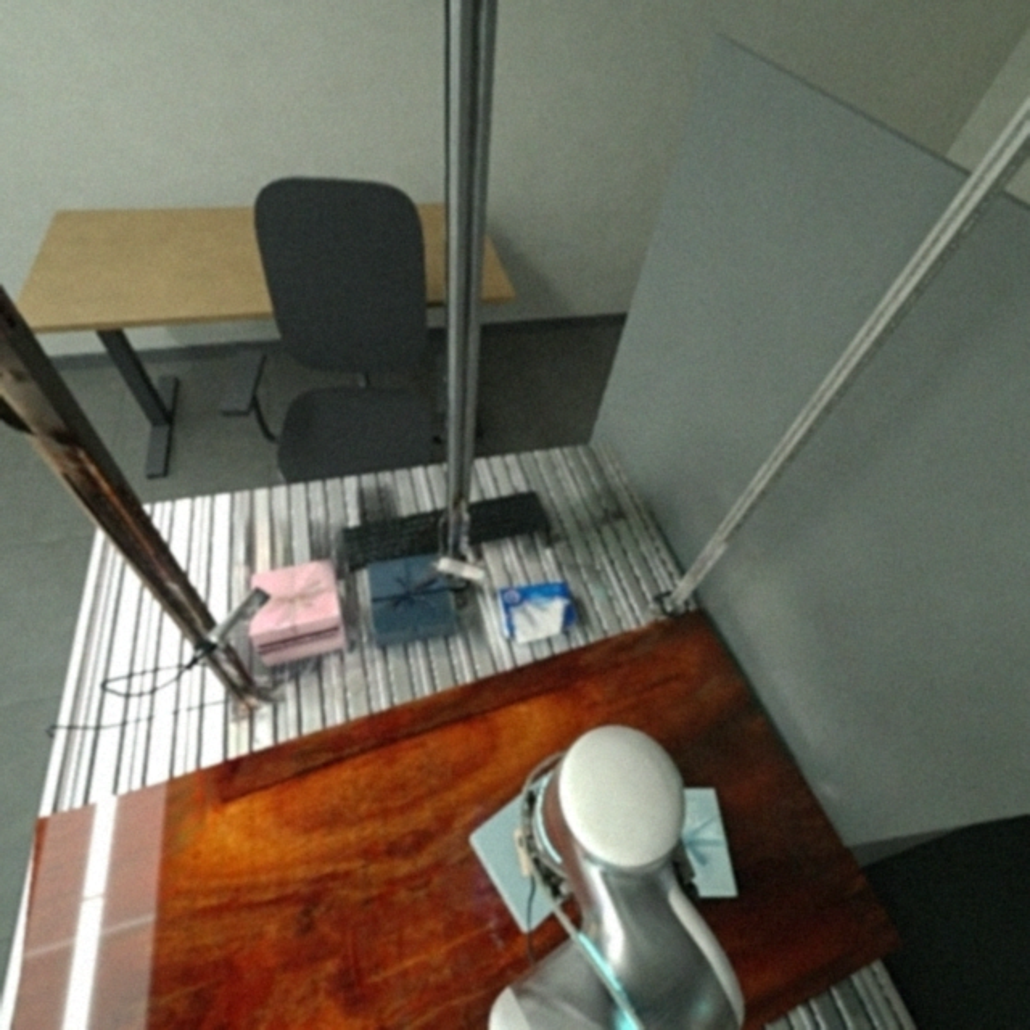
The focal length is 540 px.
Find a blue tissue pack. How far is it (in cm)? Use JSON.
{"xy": [527, 615], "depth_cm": 105.3}
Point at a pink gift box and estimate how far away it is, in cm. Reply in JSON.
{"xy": [303, 599], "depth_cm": 97.4}
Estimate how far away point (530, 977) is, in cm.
37.1
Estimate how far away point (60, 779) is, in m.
0.868
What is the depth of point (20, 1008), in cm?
70.2
